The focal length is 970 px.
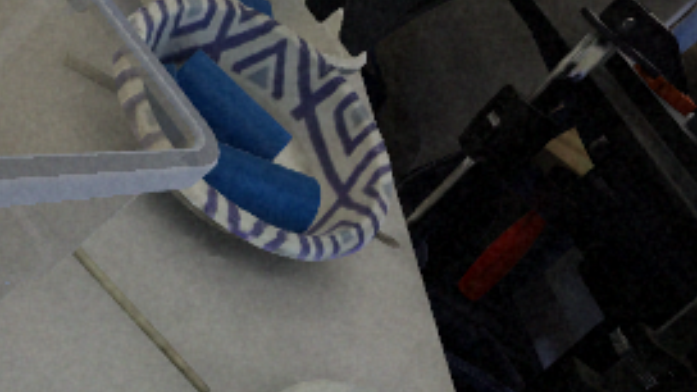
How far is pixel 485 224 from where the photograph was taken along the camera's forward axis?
3.986 feet

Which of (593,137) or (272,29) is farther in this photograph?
(593,137)

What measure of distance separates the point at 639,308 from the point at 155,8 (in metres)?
0.326

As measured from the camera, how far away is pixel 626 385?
1.435 ft

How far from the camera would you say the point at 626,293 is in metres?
1.638

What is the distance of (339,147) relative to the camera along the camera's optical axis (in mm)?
508

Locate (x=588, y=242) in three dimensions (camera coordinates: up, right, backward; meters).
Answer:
(-0.084, 0.434, -1.748)

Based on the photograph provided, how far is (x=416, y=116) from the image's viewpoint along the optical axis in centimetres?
120.4

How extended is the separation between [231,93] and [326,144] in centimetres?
7.0

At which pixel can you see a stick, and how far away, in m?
(108, 285), 0.362 m

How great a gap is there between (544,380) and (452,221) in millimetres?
646

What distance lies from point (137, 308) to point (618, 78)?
373mm

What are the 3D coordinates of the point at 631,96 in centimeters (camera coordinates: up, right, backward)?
(6.1, 17.5, -59.8)

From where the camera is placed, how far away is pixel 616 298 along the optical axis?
1649 mm

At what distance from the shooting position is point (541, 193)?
2.019ft

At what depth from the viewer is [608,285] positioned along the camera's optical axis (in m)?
1.672
